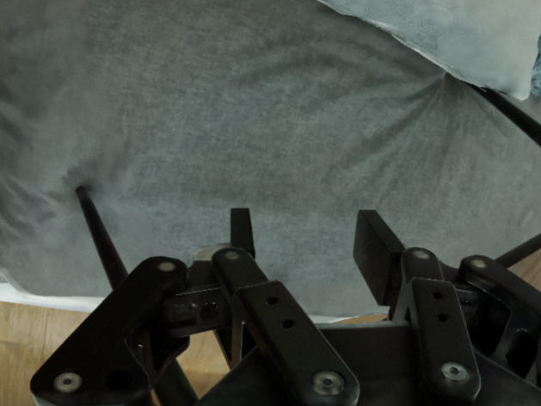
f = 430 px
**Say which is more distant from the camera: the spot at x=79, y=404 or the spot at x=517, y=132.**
the spot at x=517, y=132

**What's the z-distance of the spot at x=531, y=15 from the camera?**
roughly 0.570 m

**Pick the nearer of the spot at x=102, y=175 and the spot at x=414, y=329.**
the spot at x=414, y=329

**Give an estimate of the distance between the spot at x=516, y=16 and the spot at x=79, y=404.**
roughly 0.715 m

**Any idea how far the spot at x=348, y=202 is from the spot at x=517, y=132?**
roughly 0.447 m

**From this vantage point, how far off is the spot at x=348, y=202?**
roughly 0.819 m

